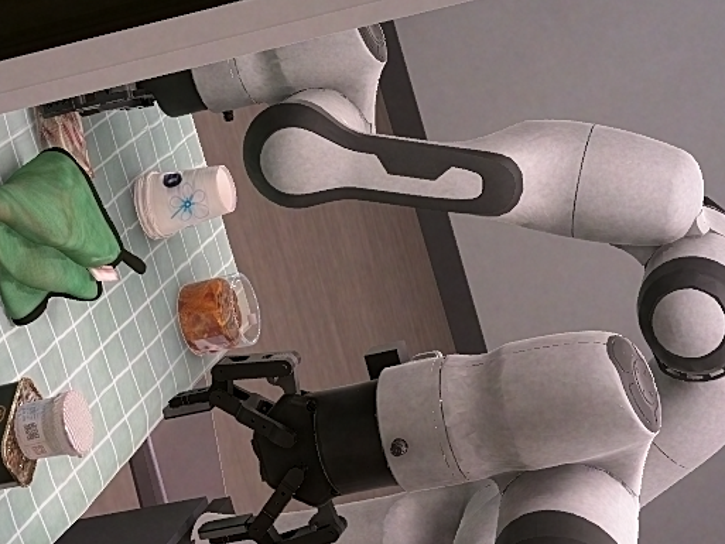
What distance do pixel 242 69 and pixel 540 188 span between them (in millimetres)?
309

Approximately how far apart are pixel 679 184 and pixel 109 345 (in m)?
0.601

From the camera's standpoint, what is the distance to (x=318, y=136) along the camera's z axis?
2072 millimetres

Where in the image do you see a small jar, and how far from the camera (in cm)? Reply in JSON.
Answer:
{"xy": [40, 423], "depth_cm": 183.9}

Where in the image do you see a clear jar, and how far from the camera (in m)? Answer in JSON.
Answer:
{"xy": [190, 305], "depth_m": 2.454}

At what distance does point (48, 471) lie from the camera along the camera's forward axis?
2092mm

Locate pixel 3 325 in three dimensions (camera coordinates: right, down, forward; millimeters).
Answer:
(-332, 50, 2066)

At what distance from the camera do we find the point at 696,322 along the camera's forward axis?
204.6 centimetres

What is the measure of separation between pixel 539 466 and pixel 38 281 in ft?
2.310

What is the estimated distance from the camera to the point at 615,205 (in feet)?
6.852

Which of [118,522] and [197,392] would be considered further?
[118,522]

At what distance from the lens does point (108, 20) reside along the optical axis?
106.1 centimetres

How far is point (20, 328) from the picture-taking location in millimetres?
2096

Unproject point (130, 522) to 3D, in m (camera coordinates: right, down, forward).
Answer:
(-0.251, 0.271, 2.423)

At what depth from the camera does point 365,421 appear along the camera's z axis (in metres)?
1.529

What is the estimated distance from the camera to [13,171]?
7.053ft

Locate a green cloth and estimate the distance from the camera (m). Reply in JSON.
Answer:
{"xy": [40, 223], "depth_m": 2.032}

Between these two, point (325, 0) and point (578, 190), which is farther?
point (578, 190)

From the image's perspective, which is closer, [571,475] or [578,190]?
[571,475]

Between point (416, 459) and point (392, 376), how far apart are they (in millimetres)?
61
